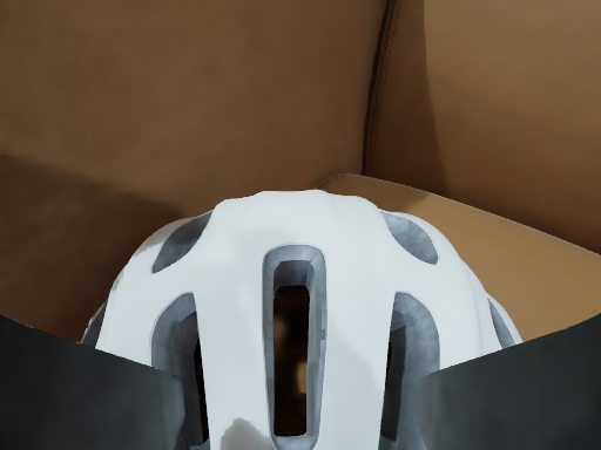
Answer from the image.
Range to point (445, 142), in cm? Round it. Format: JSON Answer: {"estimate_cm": 42}
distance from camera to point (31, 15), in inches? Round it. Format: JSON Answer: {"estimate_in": 6}
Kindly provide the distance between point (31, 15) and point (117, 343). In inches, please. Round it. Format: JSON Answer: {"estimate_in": 5}
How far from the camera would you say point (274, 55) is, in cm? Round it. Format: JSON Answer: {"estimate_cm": 28}
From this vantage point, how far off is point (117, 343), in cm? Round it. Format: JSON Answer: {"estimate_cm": 14}
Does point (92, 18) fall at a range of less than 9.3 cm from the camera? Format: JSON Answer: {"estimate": false}
